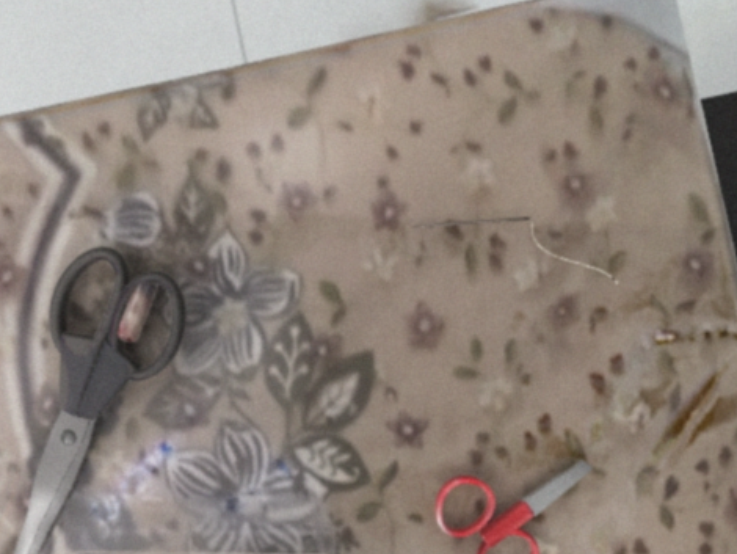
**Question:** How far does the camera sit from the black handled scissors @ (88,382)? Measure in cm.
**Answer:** 18.2 cm from the camera.

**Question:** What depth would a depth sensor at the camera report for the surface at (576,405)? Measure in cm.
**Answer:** Roughly 21.1 cm from the viewpoint.

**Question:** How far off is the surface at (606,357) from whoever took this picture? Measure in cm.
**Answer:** Depth: 21.3 cm.

